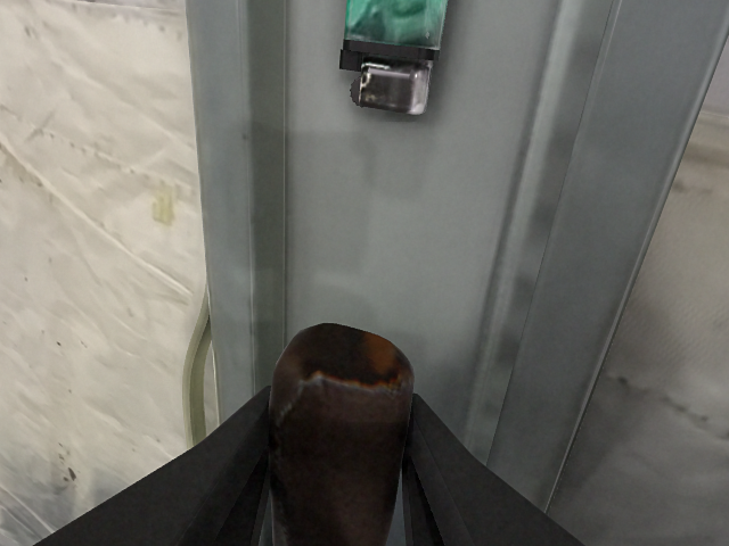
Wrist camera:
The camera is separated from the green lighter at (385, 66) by 11.8 cm.
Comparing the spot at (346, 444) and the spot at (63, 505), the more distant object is the spot at (63, 505).
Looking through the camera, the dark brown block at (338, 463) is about 9.6 cm away.
